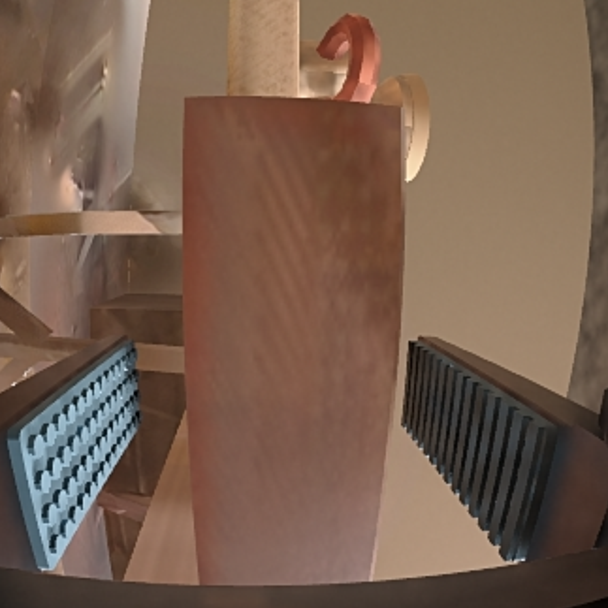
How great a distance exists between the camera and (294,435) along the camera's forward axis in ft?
0.318

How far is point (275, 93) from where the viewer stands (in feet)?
0.918

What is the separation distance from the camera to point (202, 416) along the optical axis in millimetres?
94

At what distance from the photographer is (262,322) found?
0.306 ft

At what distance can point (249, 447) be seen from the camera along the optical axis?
0.315 ft

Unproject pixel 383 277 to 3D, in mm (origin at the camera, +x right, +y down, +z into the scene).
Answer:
(16, -6, 95)

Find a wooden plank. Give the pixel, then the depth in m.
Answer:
(294, 272), 0.093 m

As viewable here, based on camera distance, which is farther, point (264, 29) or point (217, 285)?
point (264, 29)

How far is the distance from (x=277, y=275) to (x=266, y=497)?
1.93 inches

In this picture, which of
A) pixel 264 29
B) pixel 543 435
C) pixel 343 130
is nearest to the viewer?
pixel 543 435

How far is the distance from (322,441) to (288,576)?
38mm

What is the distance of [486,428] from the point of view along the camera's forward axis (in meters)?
0.070

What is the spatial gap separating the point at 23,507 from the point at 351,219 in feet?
0.251

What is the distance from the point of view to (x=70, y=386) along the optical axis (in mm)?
67

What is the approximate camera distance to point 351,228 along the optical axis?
9.3 cm

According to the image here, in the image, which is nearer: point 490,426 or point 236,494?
point 490,426

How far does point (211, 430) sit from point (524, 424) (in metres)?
0.062

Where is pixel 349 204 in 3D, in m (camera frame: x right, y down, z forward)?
(0.009, -0.020, 0.093)
